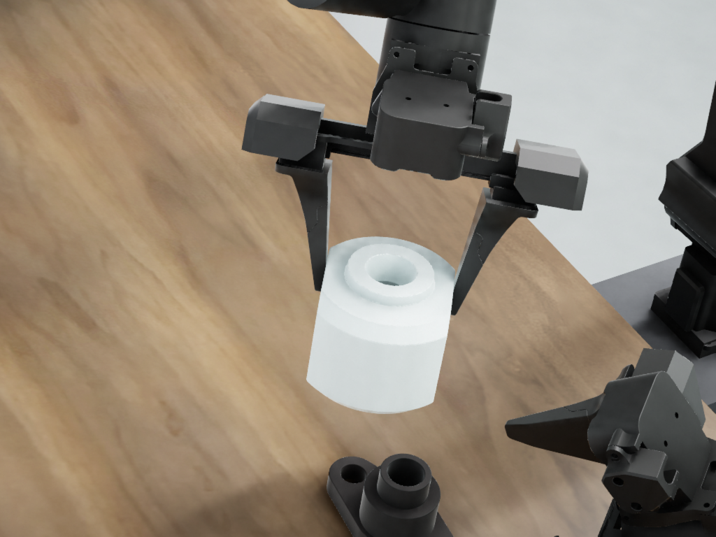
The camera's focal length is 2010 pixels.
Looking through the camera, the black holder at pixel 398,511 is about 1.13 metres away.
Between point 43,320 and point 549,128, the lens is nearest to point 43,320.
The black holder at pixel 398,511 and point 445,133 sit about 0.23 metres from each other.
